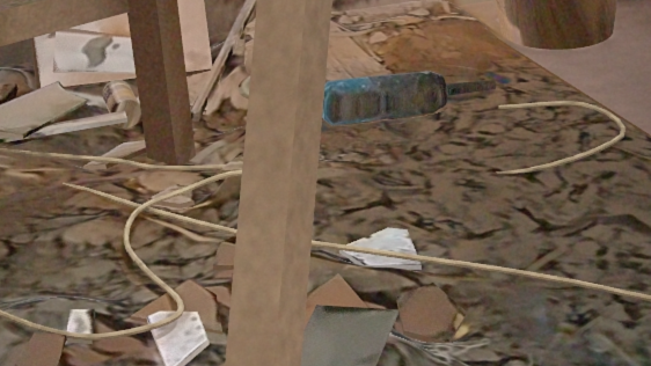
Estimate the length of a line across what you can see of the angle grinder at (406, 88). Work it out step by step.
Real size ≈ 5.5 cm
Edge pixels: (405, 73), (410, 115)
Size in pixels = sqrt((410 - 405)^2 + (115 - 73)^2) = 42 px
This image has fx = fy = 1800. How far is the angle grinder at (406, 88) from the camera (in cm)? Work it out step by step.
Distance from the camera = focal length * real size / size in pixels = 1800 * 5.5 / 42 = 235.7 cm
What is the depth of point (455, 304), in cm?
188.0
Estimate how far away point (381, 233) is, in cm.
202.9
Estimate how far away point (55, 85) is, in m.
2.436
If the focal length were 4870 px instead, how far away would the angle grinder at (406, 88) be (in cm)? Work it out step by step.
Distance from the camera = focal length * real size / size in pixels = 4870 * 5.5 / 42 = 637.7 cm
